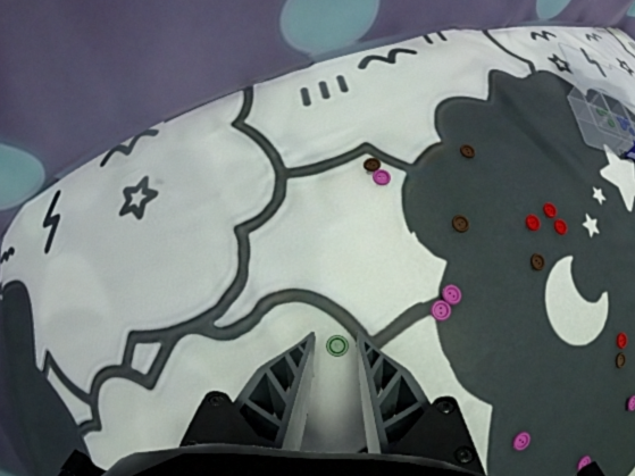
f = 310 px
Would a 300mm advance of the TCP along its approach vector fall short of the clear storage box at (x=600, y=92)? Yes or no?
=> no
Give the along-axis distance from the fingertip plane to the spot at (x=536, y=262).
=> 34mm
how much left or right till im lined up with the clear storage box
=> 257mm to the right
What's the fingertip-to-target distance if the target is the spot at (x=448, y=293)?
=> 66mm
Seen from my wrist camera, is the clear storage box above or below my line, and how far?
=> 159mm up
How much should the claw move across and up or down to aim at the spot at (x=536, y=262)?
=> 124mm to the right, 24mm up
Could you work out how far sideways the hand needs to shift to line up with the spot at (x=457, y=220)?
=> 72mm to the right
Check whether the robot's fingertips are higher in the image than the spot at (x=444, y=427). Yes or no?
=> yes
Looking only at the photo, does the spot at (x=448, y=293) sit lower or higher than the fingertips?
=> higher
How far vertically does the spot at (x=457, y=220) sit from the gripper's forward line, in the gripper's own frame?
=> 47mm up
